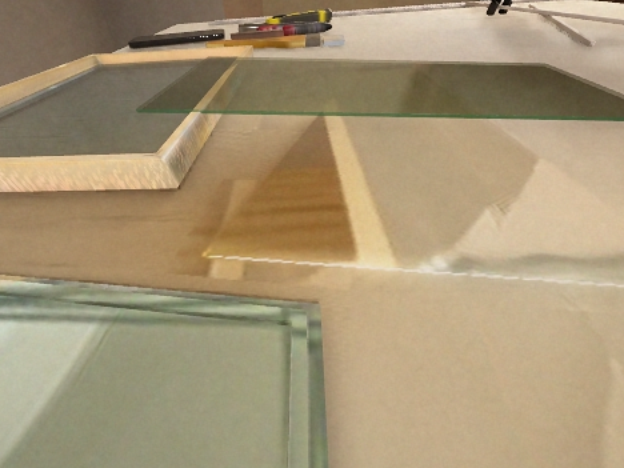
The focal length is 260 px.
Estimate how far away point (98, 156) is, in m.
0.129
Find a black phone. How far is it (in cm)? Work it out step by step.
Position in the image: (198, 38)
Edges: (128, 43), (225, 34)
Size in pixels = sqrt((225 - 128)^2 + (43 - 34)^2) = 97 px
Actual size: about 16.8 cm
Depth = focal length * actual size / size in pixels = 260 * 16.8 / 97 = 45.0 cm
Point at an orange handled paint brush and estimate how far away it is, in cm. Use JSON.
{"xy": [298, 39], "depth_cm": 39.0}
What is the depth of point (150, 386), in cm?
6.2
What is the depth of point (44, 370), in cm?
6.6
